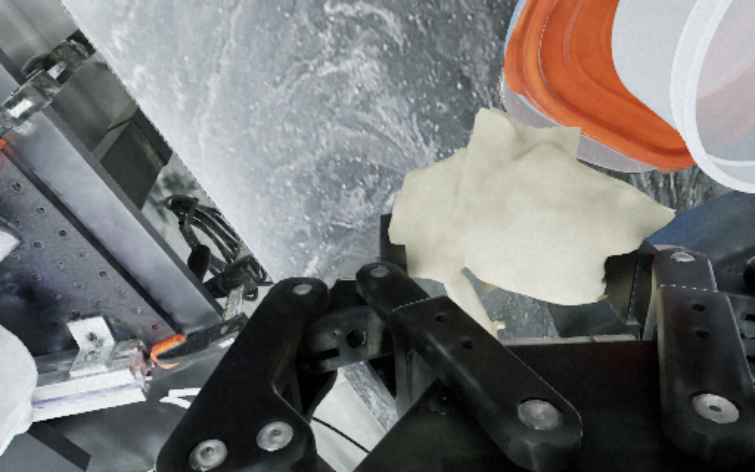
Does the food container at 603,160 lie closer than 30 centimetres to the tips of the claw?
=> Yes
